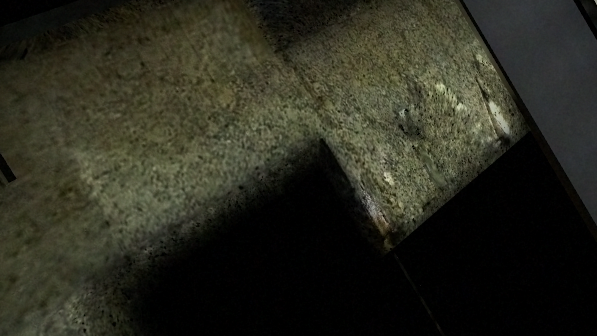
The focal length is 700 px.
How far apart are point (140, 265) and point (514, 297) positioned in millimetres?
1188

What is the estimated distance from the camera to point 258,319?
5.404ft

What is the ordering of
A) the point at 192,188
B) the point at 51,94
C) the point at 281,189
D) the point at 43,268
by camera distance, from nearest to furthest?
the point at 43,268, the point at 51,94, the point at 192,188, the point at 281,189

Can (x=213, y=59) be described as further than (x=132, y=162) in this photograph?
Yes

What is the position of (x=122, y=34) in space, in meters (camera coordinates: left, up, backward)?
(0.422, 0.320, -1.672)

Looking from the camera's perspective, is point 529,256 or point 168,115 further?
point 529,256

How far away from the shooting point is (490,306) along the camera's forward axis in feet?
6.790

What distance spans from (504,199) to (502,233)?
0.118m

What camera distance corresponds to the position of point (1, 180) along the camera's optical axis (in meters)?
1.425

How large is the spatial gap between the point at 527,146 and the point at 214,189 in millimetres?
1214

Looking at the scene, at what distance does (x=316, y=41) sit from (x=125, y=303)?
0.931 m

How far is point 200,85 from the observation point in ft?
5.736

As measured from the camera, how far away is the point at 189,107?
5.620 feet

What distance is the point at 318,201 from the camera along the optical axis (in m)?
1.841

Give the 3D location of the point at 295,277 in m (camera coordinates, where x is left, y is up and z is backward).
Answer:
(0.007, -0.272, -1.736)

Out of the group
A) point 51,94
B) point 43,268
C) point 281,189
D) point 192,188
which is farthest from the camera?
point 281,189

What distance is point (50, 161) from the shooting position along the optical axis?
4.889 feet

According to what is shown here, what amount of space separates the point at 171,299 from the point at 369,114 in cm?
82.0

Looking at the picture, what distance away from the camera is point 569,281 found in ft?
7.536

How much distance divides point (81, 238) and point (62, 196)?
98 millimetres

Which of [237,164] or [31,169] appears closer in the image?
[31,169]

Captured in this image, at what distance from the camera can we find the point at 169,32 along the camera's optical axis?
5.723 feet

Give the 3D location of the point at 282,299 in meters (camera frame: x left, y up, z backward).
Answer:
(0.039, -0.320, -1.698)
